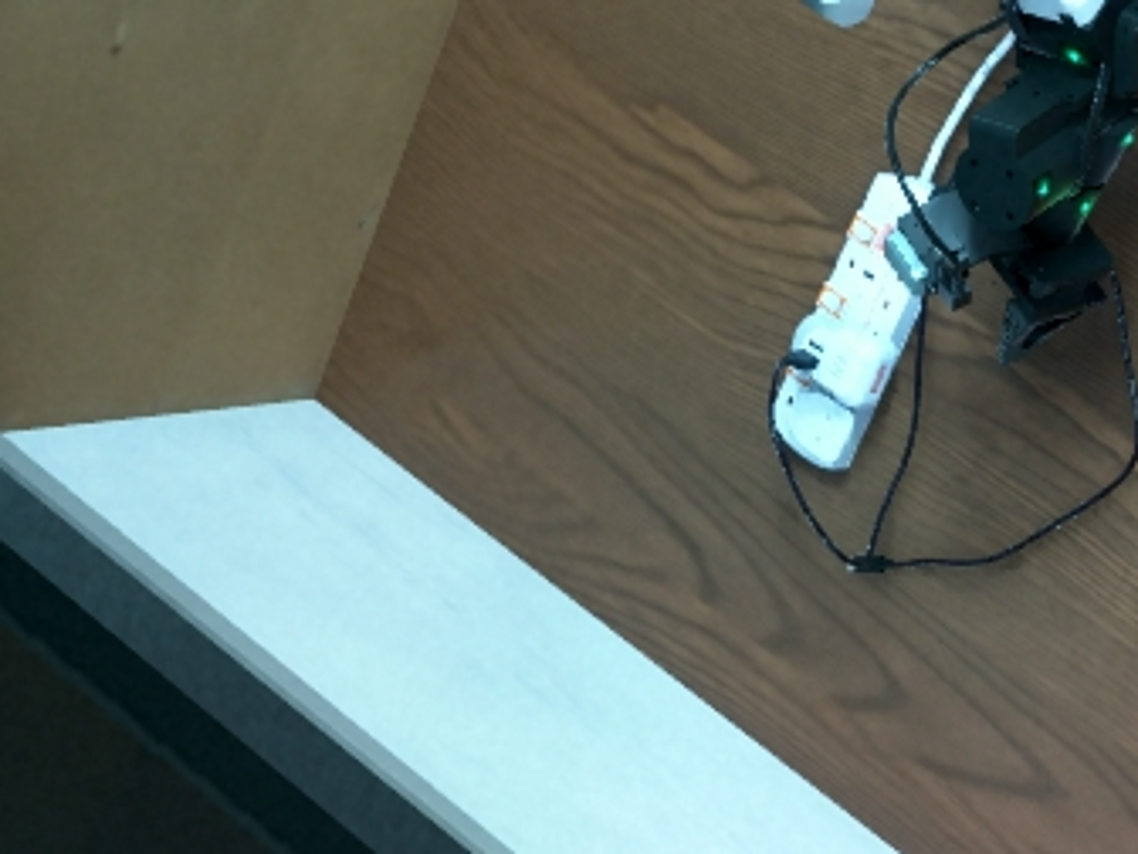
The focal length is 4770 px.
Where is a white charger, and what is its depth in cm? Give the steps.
Position in the image: (841, 350)
Edges: (792, 339), (886, 380)
Span in the image = sqrt((886 - 792)^2 + (380 - 339)^2) = 103 px
Actual span: about 7.2 cm
Depth = focal length * actual span / span in the image = 4770 * 7.2 / 103 = 333.4 cm
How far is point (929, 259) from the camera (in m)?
2.914
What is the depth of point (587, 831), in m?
3.090
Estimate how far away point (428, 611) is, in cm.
329.5
